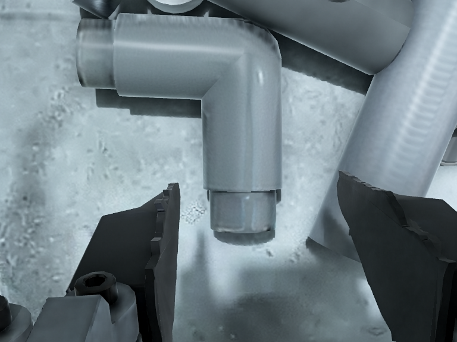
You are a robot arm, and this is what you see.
Operator: Determine the axial distance between the fingertips and the grey pipe elbow fitting seen at <249, 100>.
Robot: 1.3 inches
Operator: The spot at pixel <285, 21>: how do the jaws need to move on all three axes to get there?
Robot: 0.4 inches right, 1.6 inches up, 1.5 inches forward
Operator: pointing at the spot at pixel <100, 51>: required horizontal and vertical move
Robot: 1.8 inches left, 1.2 inches up
Operator: Under 1 inch from my fingertips to the spot at pixel <134, 40>? Write 1 for yes and 0 for no.
Robot: 0
Operator: find the forward offset of the spot at pixel <100, 51> from the fingertips along the gripper's pointing direction
Robot: 1.6 inches
